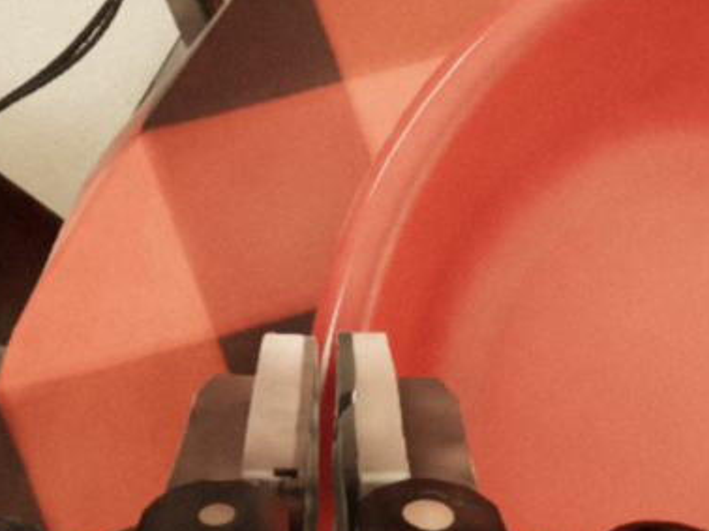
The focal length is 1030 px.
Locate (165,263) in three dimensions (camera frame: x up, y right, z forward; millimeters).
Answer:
(0, -36, 196)

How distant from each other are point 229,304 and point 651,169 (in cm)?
8.2

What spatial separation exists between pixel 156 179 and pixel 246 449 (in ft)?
0.36

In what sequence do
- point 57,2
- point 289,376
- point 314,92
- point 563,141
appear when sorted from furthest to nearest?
point 57,2 → point 314,92 → point 563,141 → point 289,376

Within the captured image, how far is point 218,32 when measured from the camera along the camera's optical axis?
7.93 inches

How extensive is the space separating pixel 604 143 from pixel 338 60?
2.13 inches

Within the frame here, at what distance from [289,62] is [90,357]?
69 mm

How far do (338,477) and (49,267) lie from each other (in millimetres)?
112

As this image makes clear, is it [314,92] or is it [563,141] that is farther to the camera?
[314,92]

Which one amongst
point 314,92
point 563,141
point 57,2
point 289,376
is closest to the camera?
point 289,376

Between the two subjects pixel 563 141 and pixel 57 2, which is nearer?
pixel 563 141

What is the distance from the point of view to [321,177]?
0.656 feet

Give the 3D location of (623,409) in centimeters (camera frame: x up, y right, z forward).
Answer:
(-2.6, 4.8, 18.6)

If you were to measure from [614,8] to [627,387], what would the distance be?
70 millimetres

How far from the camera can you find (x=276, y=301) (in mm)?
197

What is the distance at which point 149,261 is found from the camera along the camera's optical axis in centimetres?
19.6

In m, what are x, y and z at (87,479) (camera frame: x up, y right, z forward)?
(-0.040, -0.050, 0.191)

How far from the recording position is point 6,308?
57.9 cm

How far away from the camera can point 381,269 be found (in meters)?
0.13

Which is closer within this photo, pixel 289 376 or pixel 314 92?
pixel 289 376

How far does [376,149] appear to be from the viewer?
201 millimetres

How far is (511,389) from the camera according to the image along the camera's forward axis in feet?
0.60

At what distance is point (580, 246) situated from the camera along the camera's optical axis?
188 mm
